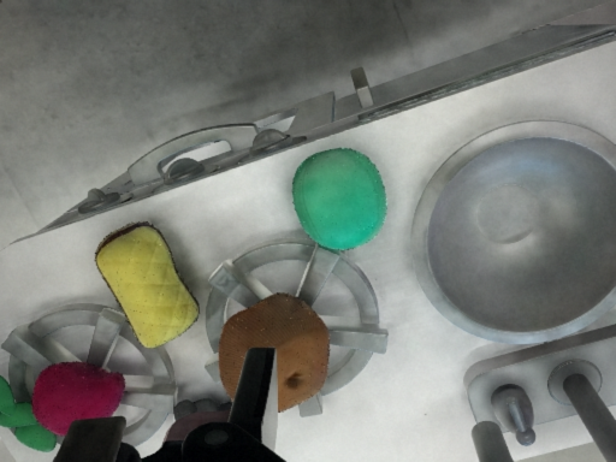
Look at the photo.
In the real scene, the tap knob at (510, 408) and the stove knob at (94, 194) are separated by 352 mm, point to point.
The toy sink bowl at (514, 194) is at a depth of 486 mm.
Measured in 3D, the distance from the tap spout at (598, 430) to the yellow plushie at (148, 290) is 311 mm.
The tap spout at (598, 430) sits 404 mm from the camera.
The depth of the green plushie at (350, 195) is 391 mm.
